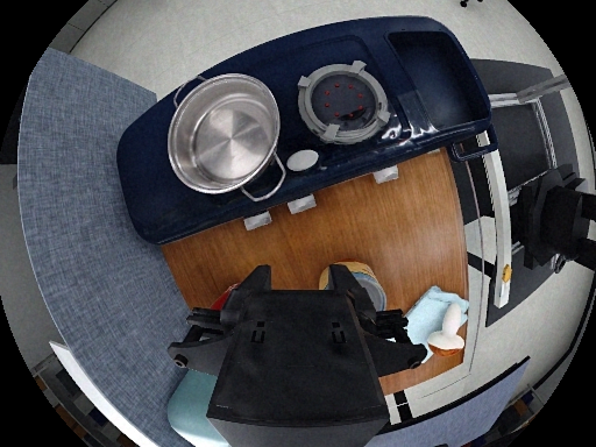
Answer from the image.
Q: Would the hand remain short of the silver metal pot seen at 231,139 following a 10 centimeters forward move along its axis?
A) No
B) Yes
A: A) No
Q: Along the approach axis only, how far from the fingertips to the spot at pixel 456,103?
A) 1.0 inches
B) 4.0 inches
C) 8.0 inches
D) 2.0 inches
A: B) 4.0 inches
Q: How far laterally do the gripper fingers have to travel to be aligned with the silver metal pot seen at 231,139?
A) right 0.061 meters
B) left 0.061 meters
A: B) left 0.061 meters
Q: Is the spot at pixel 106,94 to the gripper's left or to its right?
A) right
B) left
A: B) left
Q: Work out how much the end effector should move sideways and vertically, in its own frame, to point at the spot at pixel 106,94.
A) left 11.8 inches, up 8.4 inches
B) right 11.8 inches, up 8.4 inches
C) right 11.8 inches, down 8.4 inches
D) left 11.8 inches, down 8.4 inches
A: A) left 11.8 inches, up 8.4 inches
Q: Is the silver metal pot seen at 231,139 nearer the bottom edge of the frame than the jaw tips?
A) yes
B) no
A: B) no
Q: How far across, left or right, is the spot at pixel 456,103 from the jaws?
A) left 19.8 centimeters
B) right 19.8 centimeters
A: B) right 19.8 centimeters
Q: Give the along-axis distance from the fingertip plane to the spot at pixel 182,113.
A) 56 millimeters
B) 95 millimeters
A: A) 56 millimeters
